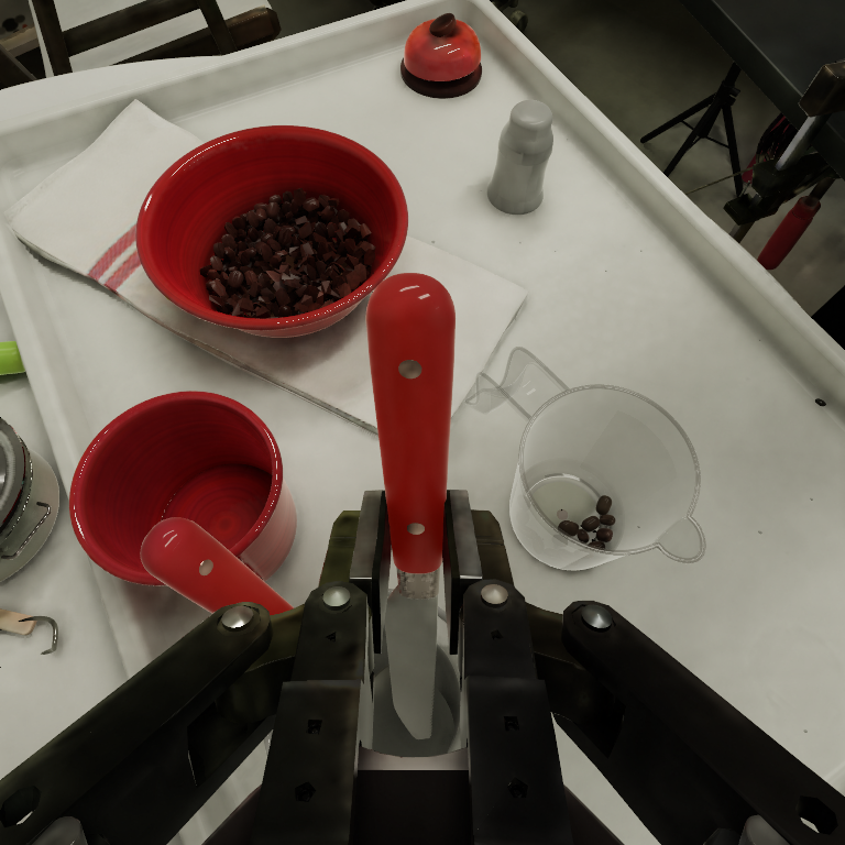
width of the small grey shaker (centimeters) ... 3.6
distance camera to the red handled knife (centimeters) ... 10.6
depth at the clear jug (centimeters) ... 31.5
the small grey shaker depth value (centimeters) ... 37.8
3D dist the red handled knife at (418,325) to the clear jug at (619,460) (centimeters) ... 23.9
